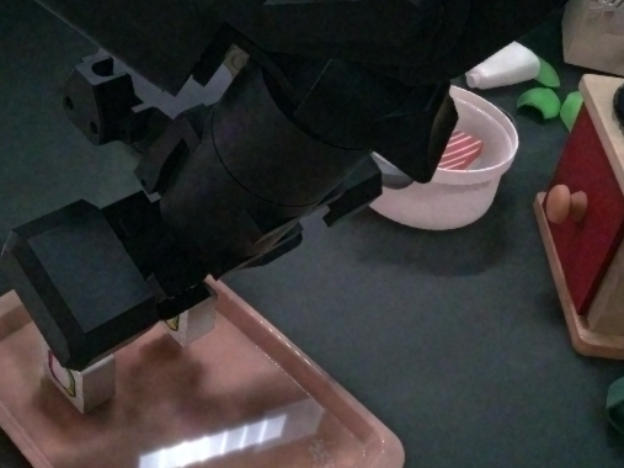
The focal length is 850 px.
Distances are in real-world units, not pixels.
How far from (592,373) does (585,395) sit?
0.065 feet

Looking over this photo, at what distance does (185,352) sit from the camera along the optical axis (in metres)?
0.471

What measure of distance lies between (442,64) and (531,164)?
435 mm

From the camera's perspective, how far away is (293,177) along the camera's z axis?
304mm

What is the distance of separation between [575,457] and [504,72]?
38.2 cm

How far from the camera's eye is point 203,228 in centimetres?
35.0

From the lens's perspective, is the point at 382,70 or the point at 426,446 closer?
the point at 382,70

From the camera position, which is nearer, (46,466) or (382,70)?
(382,70)

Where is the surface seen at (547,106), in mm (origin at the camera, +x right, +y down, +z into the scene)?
(199, -108, 721)

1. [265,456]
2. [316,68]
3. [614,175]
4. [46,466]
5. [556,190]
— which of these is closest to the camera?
[316,68]

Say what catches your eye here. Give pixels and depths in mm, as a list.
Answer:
- green curved toy (548, 104): 724 mm

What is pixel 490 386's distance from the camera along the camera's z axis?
1.603 ft

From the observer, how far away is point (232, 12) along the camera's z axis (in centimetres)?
25.5

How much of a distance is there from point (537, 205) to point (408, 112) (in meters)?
0.359

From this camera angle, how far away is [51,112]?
63.0cm

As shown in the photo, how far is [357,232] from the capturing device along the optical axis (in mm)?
576

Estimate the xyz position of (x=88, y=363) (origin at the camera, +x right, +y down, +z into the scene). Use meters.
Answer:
(-0.089, 0.052, 0.336)

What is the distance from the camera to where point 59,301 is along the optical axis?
327 millimetres
